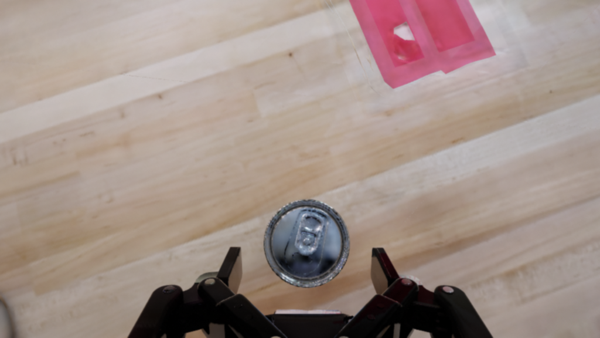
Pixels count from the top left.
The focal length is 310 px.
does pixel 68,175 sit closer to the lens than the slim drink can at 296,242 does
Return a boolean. False
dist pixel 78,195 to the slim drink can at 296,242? They're about 26.9 centimeters apart.
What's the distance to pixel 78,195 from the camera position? The camera is 32.5 centimeters from pixel 78,195.
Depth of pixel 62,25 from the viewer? It's roughly 35.9 centimeters from the lens.
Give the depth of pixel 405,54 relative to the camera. Depth: 34.9 centimeters.
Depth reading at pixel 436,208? Depth: 32.2 centimeters.
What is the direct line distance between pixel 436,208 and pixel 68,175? I'd say 38.7 centimeters.
